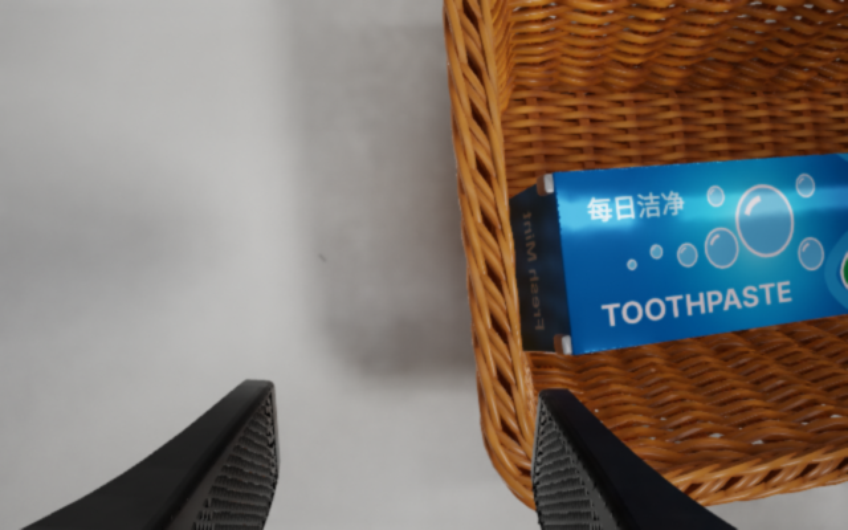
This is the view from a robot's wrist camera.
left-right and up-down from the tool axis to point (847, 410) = right by 16.2 cm; down by 5.9 cm
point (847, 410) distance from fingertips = 19.2 cm
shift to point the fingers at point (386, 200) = left by 1.2 cm; up by 0.5 cm
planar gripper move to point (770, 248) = right by 12.0 cm; up by 0.5 cm
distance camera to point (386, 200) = 25.9 cm
